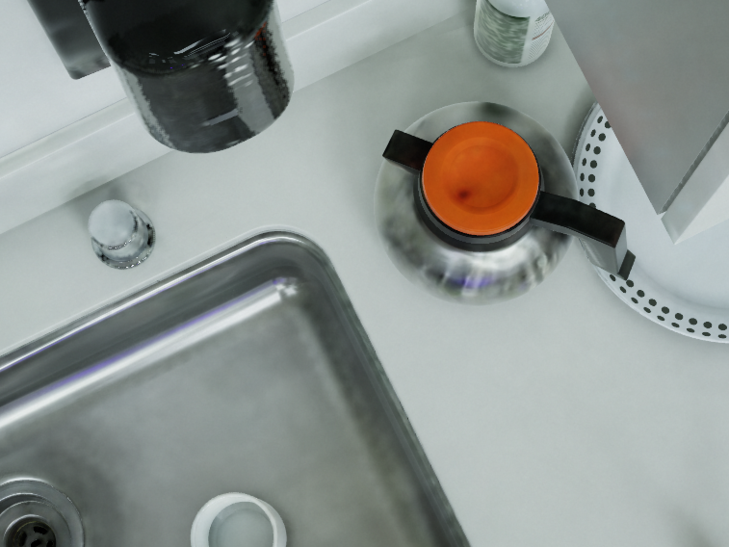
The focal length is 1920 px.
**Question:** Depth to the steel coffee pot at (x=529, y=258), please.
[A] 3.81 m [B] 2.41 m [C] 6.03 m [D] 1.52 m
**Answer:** D

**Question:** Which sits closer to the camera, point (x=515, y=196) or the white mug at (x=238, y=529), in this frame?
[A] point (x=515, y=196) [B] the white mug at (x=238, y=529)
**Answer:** A

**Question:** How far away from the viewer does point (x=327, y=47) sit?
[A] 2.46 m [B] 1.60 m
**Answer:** B

